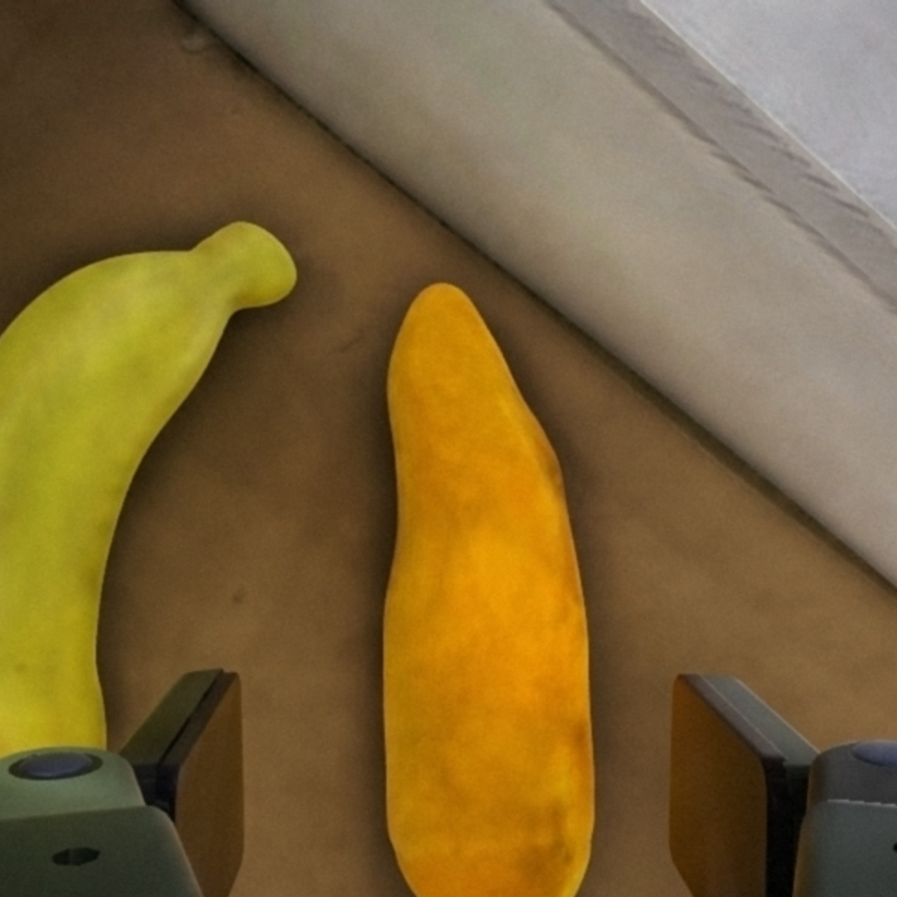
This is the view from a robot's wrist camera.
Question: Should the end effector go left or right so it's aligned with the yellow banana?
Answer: left

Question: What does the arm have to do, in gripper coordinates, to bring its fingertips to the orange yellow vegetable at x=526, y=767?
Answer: right 0.012m, down 0.013m, forward 0.042m

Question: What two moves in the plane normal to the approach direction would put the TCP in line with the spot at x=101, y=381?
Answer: left 0.052m, up 0.046m

